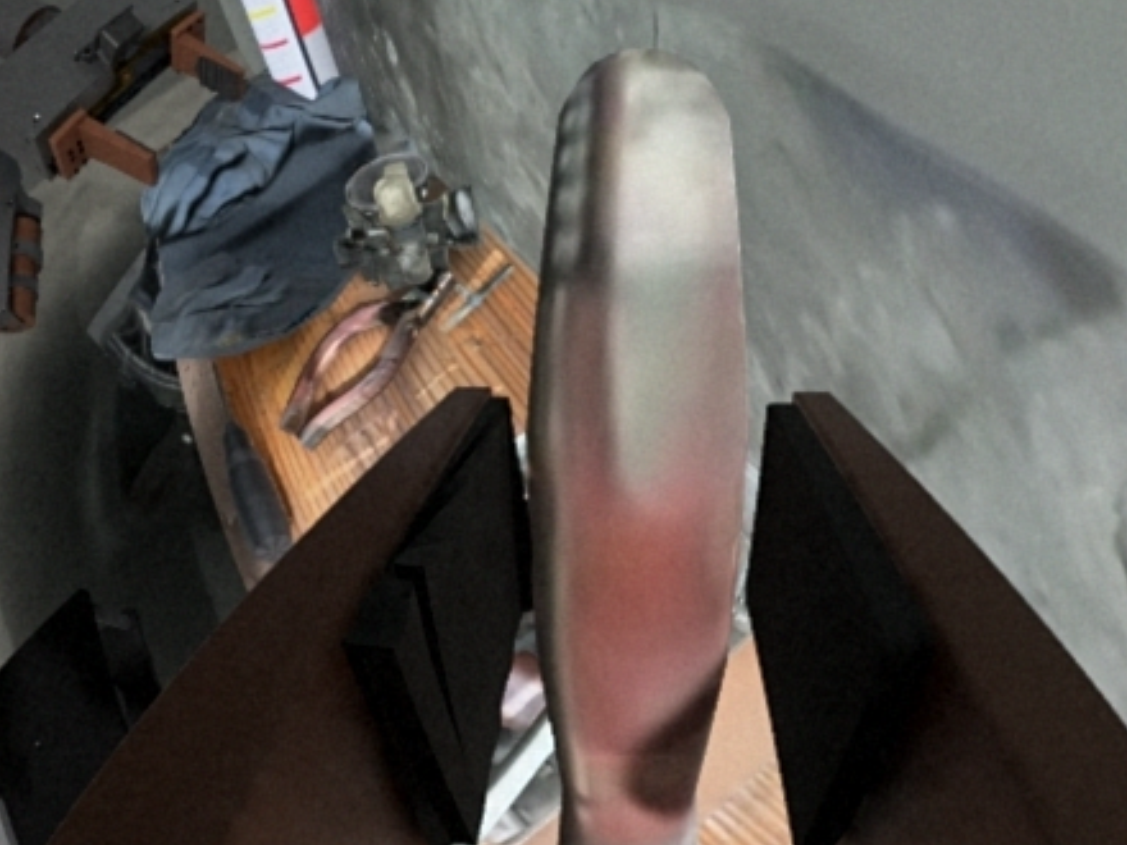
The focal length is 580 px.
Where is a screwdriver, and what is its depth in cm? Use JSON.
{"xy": [628, 828], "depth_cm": 5.6}
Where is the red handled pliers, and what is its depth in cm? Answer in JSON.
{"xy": [390, 313], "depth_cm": 32.5}
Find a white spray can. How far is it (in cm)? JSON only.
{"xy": [311, 62], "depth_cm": 43.5}
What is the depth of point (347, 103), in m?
0.414
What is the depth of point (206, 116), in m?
0.437
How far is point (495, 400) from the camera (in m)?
0.057
